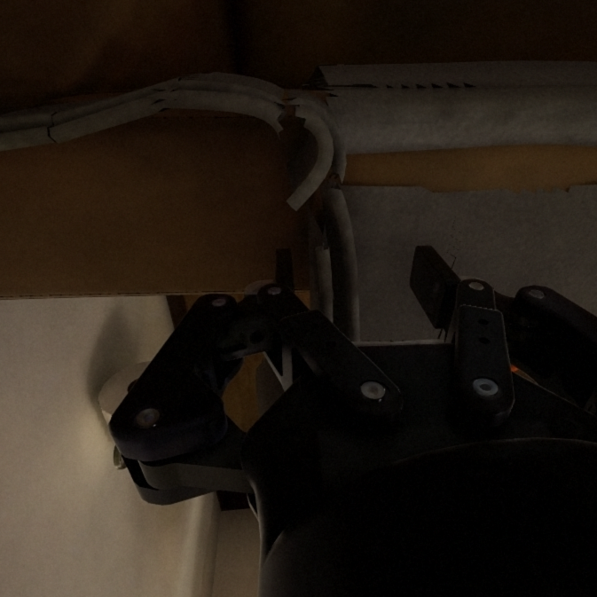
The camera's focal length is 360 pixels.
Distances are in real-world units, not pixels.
As the crow flies, point (98, 315) to point (554, 278) is 22 inches.
The distance of point (488, 390) from point (129, 168) is about 7 inches.
Between point (263, 25) and point (506, 330), the distance is 15 inches.
In this image, the depth of point (263, 25) is roughly 14 inches.
From the camera's viewpoint, the closer of point (133, 263) and point (506, 330) is point (506, 330).
The distance between the camera and point (129, 168) comes out to 7 inches.
